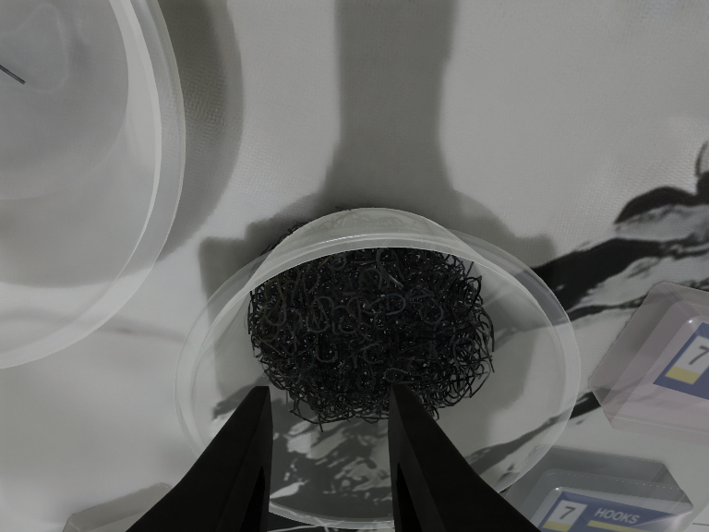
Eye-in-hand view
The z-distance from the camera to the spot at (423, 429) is 8.6 cm.
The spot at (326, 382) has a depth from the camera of 17.3 cm.
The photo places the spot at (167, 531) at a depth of 6.2 cm.
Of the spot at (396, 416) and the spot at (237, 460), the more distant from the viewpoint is the spot at (396, 416).
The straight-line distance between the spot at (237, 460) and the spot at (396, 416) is 3.2 cm.
